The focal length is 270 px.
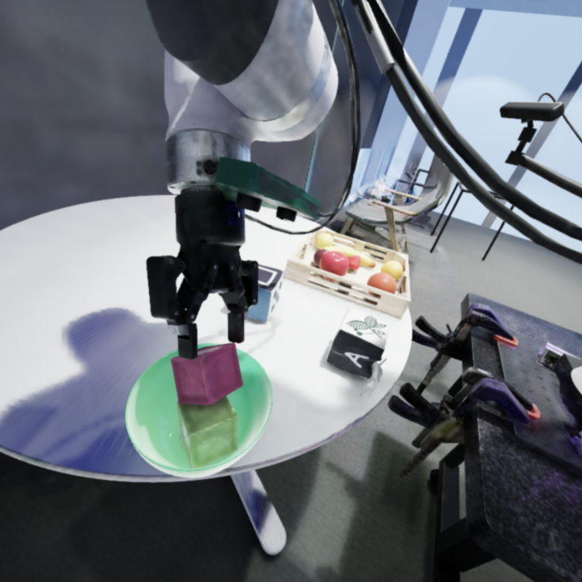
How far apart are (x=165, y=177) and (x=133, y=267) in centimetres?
78.7

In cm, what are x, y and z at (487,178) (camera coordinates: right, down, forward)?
(8.9, -5.1, 12.3)

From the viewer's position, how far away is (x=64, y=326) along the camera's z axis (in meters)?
0.44

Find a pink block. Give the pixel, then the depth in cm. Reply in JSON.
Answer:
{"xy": [190, 378], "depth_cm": 30.0}

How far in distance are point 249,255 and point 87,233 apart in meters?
0.41

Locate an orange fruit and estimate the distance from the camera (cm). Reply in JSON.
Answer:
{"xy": [381, 280], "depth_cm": 63.2}

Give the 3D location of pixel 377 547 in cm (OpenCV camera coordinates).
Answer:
(27.7, 82.5, 87.1)

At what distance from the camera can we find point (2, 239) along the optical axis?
1.953 ft

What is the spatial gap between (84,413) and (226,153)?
0.35 meters

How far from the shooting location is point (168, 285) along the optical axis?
0.789ft

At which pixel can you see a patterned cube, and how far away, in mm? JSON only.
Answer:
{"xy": [361, 352], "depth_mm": 433}

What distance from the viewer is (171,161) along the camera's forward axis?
26.3cm

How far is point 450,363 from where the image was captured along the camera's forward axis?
1649 mm

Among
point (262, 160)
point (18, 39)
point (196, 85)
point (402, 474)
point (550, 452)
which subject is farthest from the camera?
point (262, 160)

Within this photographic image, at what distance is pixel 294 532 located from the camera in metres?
0.86

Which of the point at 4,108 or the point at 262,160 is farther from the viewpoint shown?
the point at 262,160

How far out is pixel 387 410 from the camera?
129.5 cm

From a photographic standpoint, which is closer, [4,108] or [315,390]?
[315,390]

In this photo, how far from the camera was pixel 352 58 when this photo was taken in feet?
1.00

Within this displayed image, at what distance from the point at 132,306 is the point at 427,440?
1.957 feet
